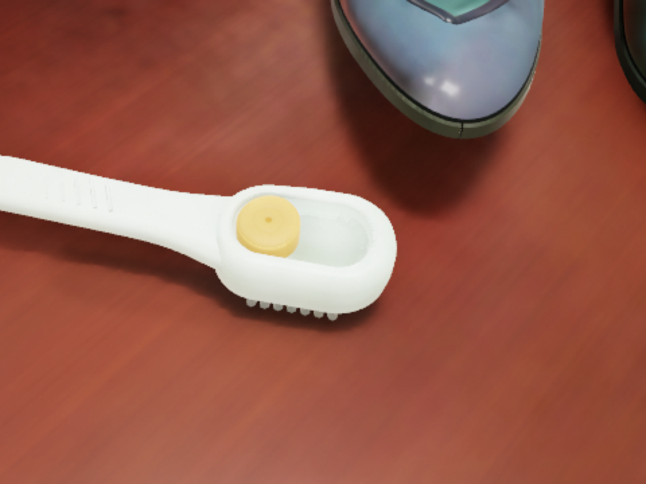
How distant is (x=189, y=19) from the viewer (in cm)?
44.7

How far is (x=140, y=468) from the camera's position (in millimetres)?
305

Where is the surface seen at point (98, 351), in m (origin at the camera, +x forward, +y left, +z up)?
(0.330, 0.084, -0.041)

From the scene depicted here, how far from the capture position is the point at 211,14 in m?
0.45

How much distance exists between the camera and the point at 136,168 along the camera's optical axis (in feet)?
1.26

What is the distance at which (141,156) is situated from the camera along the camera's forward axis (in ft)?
1.28

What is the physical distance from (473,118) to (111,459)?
0.18m

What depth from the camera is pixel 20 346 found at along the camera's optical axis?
328 mm

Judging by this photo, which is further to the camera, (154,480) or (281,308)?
(281,308)

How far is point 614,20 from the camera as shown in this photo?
0.47 meters

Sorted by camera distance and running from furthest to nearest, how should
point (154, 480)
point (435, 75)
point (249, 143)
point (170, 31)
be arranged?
1. point (170, 31)
2. point (249, 143)
3. point (435, 75)
4. point (154, 480)

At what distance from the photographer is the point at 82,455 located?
0.30 m

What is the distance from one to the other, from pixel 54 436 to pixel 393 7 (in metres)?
0.21

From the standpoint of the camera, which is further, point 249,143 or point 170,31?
point 170,31

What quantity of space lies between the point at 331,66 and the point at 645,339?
193 mm

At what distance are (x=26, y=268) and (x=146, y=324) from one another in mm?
55

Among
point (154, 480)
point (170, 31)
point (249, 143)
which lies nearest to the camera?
point (154, 480)

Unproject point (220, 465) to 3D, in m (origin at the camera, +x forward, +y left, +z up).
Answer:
(0.308, 0.036, -0.078)

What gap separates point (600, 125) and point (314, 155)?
0.14 meters

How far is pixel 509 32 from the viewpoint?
352mm

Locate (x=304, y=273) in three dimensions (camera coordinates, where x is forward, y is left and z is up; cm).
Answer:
(31.8, 0.7, -1.1)

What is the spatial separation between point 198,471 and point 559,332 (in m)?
0.15

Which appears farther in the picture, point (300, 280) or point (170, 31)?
point (170, 31)
